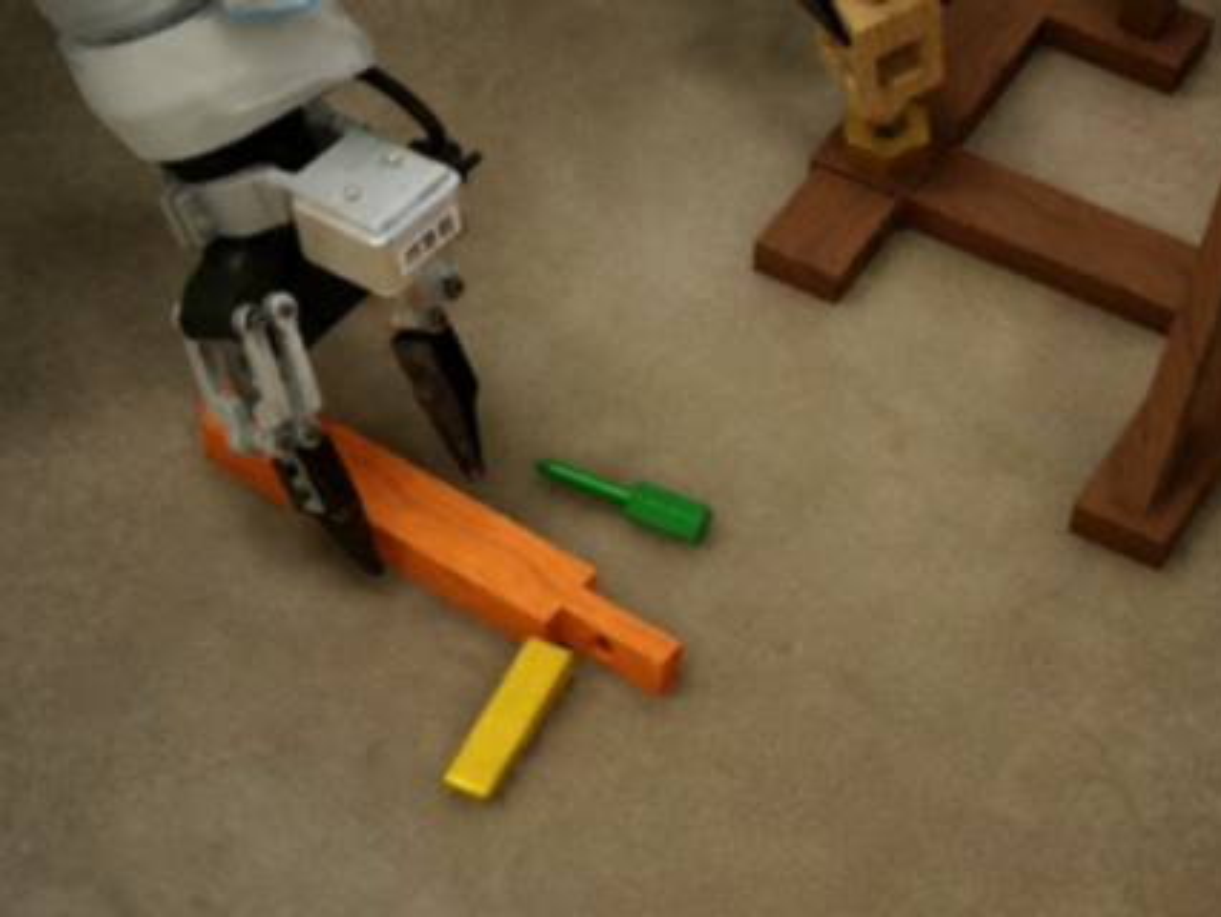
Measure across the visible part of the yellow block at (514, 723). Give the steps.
Actual size ≈ 1.9 cm
Endpoints: (484, 705), (532, 734)
Size in the image = √((532 − 484)² + (734 − 705)²) = 56 px
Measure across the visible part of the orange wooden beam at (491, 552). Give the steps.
Actual size ≈ 3.4 cm
Endpoints: (460, 607), (509, 521)
Size in the image = √((509 − 460)² + (607 − 521)²) = 99 px
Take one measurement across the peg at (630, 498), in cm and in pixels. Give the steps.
Actual size ≈ 6.7 cm
Endpoints: (536, 462), (707, 528)
Size in the image = √((707 − 536)² + (528 − 462)²) = 183 px
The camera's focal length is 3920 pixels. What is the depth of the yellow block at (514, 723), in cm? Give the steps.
Depth = focal length × actual size / size in the image = 3920 × 1.9 / 56 = 133.0 cm
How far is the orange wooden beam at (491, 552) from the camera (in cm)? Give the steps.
Depth = focal length × actual size / size in the image = 3920 × 3.4 / 99 = 134.6 cm
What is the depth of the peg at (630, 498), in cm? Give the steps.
Depth = focal length × actual size / size in the image = 3920 × 6.7 / 183 = 143.5 cm
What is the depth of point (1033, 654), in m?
1.359
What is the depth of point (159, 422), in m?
1.410
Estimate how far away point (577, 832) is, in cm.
129.5
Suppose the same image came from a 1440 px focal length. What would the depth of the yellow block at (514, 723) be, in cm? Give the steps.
Depth = focal length × actual size / size in the image = 1440 × 1.9 / 56 = 48.9 cm
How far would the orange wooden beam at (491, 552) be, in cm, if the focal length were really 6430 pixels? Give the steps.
Depth = focal length × actual size / size in the image = 6430 × 3.4 / 99 = 220.8 cm
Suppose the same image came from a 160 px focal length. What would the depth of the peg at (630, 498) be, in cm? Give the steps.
Depth = focal length × actual size / size in the image = 160 × 6.7 / 183 = 5.9 cm
